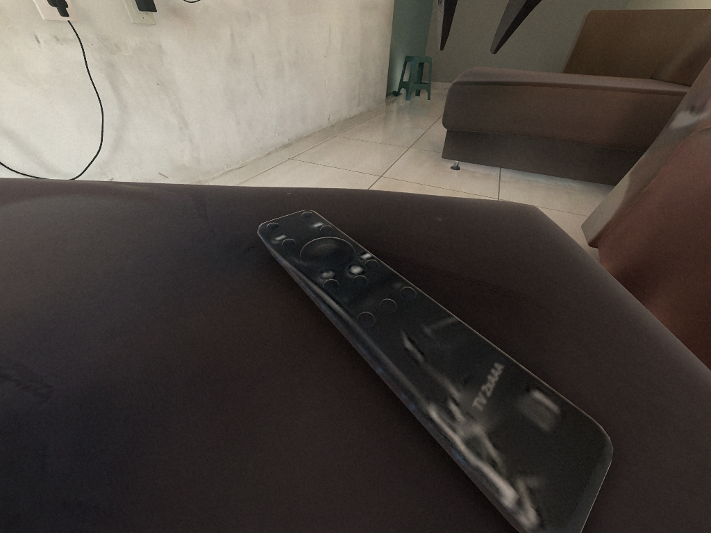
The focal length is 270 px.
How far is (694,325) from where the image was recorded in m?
0.47

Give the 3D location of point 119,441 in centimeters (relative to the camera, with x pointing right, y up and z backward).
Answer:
(-7.1, -5.3, -8.1)

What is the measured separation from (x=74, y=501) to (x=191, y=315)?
0.06 meters

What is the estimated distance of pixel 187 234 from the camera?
0.17 meters

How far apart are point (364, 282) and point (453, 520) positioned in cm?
7.3

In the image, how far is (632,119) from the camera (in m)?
1.15

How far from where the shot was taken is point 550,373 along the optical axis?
10.2 cm

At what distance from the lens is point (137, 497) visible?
0.232 ft

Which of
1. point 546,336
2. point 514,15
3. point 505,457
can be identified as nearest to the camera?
point 505,457

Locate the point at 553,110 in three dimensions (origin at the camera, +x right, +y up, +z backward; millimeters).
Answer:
(913, 720, -1237)

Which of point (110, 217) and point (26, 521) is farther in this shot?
point (110, 217)

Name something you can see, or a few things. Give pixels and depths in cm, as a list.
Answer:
- black remote (412, 353): 8.2 cm

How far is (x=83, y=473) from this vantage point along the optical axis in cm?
7.4

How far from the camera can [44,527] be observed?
0.07m

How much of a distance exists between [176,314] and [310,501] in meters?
0.09

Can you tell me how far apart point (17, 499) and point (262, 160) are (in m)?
1.59

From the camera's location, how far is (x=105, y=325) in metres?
0.11

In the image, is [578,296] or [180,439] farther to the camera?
[578,296]
